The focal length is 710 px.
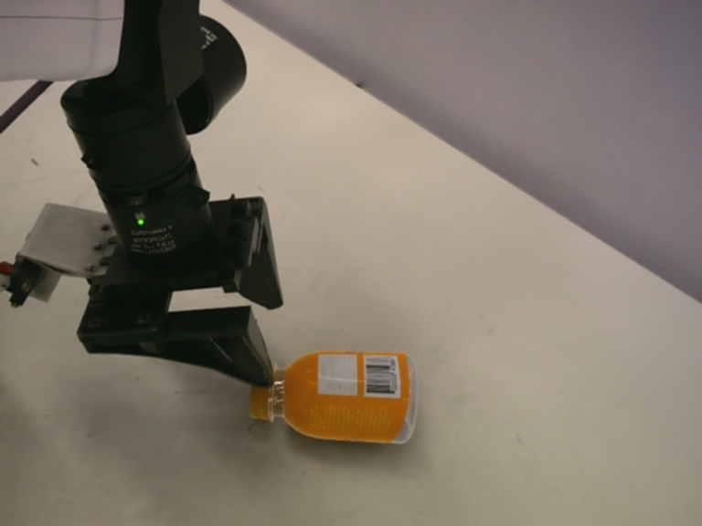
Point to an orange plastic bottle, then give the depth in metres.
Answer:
(320, 405), 0.496 metres

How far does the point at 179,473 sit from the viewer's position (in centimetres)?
51.0

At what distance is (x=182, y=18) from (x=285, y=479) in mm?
327

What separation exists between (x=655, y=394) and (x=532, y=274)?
151mm

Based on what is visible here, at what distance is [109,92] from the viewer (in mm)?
361

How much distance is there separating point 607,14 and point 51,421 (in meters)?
0.56

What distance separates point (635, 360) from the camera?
24.01 inches

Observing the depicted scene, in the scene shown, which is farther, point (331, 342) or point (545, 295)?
point (545, 295)

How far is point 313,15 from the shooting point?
34.94 inches

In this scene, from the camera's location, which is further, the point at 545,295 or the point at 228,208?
the point at 545,295

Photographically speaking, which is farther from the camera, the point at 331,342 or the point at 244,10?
the point at 244,10

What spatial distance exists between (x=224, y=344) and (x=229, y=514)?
0.446 feet

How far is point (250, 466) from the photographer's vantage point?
518 mm

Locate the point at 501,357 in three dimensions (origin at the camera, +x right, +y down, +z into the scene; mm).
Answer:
(127, 80, 601)

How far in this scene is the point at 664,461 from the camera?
546 millimetres

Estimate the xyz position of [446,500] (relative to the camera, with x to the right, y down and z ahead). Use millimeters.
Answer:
(69, 171, 511)

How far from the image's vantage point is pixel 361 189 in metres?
0.73

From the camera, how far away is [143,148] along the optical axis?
370mm
